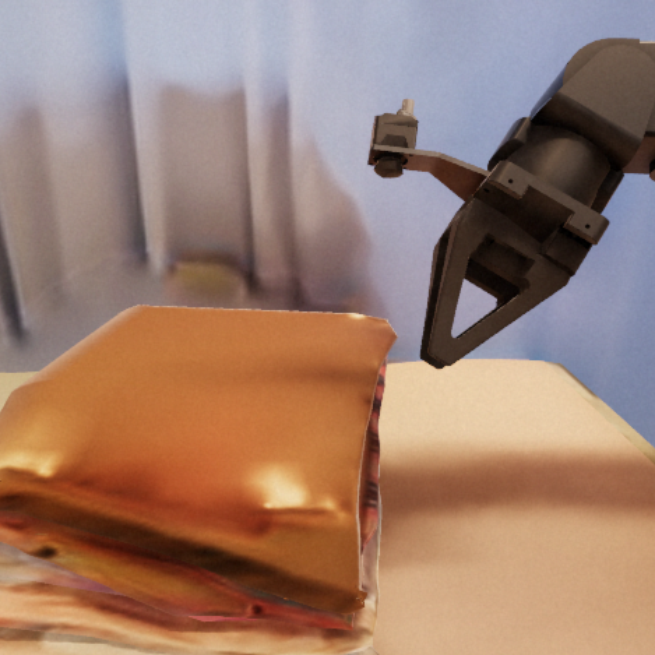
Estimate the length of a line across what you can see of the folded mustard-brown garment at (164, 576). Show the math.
Physical span ≈ 2.8 cm
Endpoints: (155, 608), (171, 557)
Apparent span = √((171 - 155)² + (608 - 557)²) = 53 px
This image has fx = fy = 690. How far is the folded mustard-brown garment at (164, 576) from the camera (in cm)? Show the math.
Depth = focal length × physical span / apparent span = 690 × 2.8 / 53 = 36.5 cm
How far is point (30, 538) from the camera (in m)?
0.389
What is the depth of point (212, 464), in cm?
41.2
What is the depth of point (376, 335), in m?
0.551
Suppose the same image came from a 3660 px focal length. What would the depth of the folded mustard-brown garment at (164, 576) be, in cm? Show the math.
Depth = focal length × physical span / apparent span = 3660 × 2.8 / 53 = 193.4 cm
